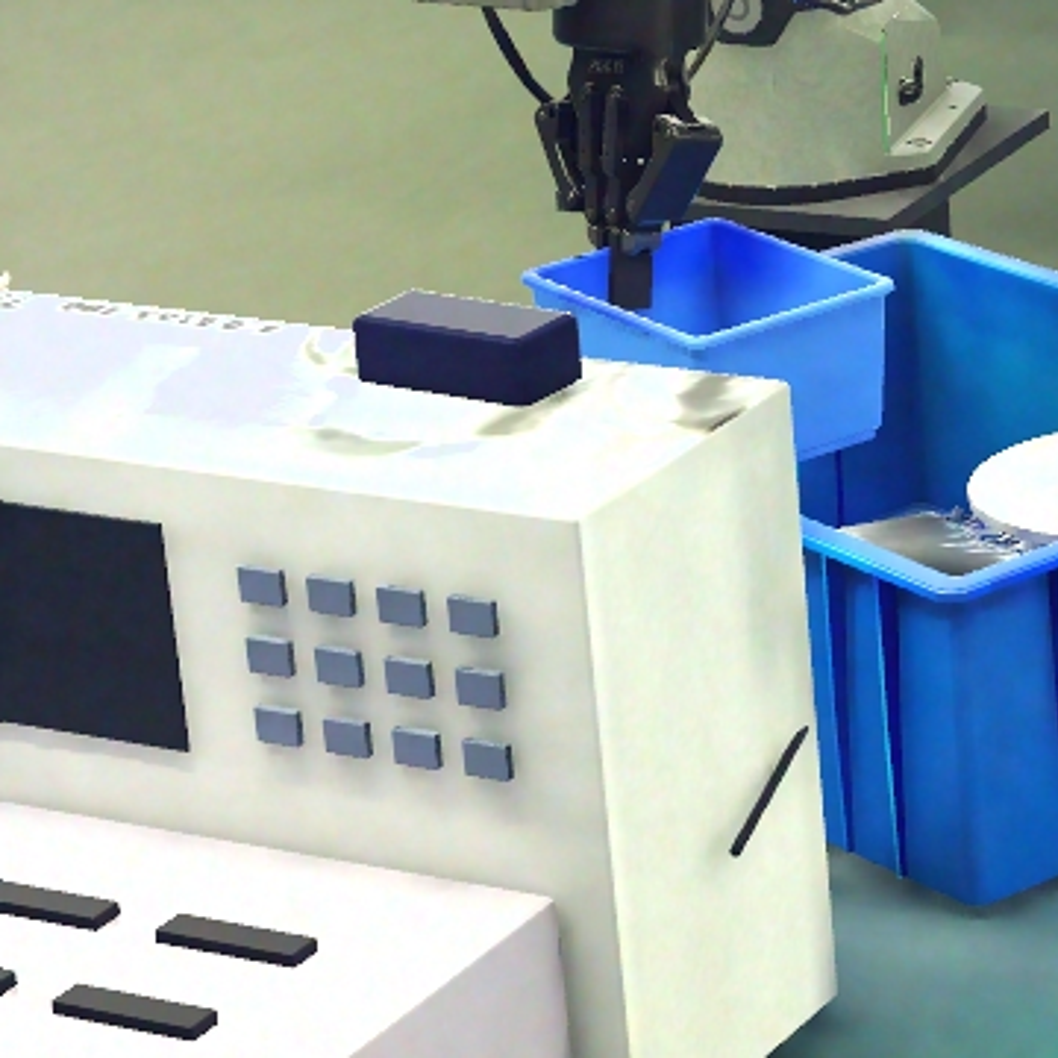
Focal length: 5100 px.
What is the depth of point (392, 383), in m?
2.209
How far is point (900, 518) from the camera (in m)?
2.831
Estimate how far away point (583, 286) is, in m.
2.465
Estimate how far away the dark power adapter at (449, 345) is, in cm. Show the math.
Physical size ≈ 10.2 cm
Endpoints: (352, 331), (581, 365)
Size in pixels = √((581 - 352)² + (365 - 331)²) = 232 px
Distance from the camera = focal length · physical size / size in pixels = 5100 · 10.2 / 232 = 224.2 cm
